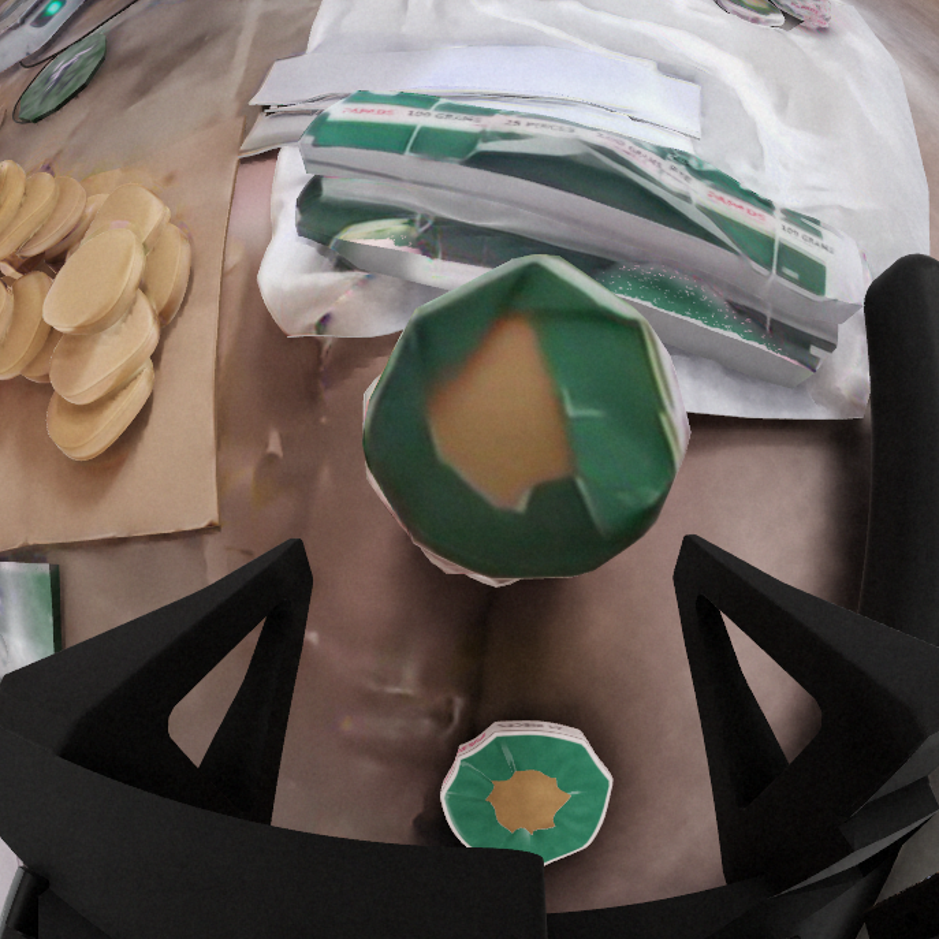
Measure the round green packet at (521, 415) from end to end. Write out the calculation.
Actual size ≈ 9.3 cm
Opposite edges: (447, 292), (608, 560)
Size in pixels = √((608 - 447)² + (560 - 292)²) = 313 px
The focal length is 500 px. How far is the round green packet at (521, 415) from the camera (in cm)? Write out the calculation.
Distance = focal length × actual size / size in pixels = 500 × 9.3 / 313 = 14.9 cm
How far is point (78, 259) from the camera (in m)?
0.27
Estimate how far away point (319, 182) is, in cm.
29.1
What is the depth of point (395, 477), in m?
0.14
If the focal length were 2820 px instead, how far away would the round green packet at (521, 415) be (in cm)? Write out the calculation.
Distance = focal length × actual size / size in pixels = 2820 × 9.3 / 313 = 83.8 cm
